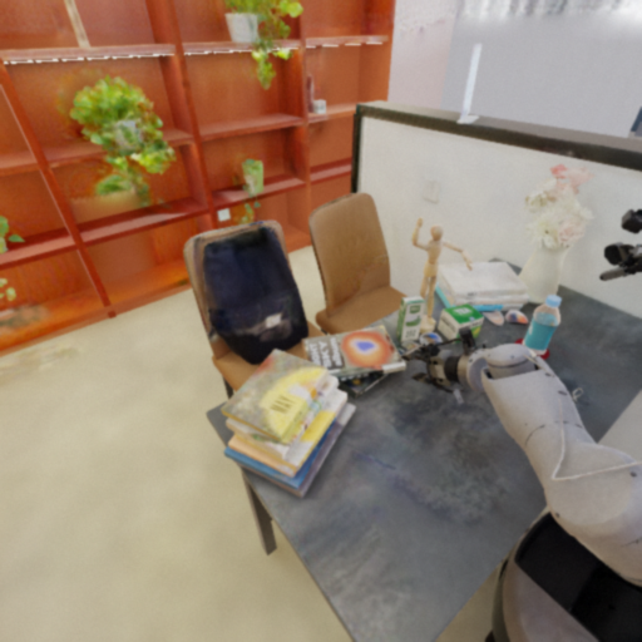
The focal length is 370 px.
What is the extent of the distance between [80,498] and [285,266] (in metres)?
1.231

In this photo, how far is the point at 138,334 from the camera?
226.0 centimetres

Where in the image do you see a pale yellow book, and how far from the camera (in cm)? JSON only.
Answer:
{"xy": [296, 462], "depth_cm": 68.6}

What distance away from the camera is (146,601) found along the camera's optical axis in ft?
3.955

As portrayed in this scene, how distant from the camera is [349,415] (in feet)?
2.723

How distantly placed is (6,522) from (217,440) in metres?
0.805

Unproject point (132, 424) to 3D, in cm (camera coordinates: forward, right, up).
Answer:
(174.5, -89.0, -48.8)

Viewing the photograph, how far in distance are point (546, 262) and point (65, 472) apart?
1985mm

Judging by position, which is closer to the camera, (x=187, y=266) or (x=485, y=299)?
(x=485, y=299)

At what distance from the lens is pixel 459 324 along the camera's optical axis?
998 millimetres

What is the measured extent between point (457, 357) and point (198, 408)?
141.6 centimetres

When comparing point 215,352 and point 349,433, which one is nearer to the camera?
point 349,433

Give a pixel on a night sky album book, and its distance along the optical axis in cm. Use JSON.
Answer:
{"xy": [346, 349], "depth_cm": 96.3}

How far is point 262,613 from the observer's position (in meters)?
1.175

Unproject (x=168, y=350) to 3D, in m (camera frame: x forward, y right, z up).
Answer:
(2.142, -0.882, -0.171)

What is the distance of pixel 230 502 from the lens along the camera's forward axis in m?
1.453

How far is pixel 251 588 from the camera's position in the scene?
1228 millimetres

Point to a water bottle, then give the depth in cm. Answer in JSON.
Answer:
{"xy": [552, 317], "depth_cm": 92.2}

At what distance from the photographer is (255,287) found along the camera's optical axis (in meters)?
1.309

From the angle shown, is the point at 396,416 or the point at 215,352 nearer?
the point at 396,416
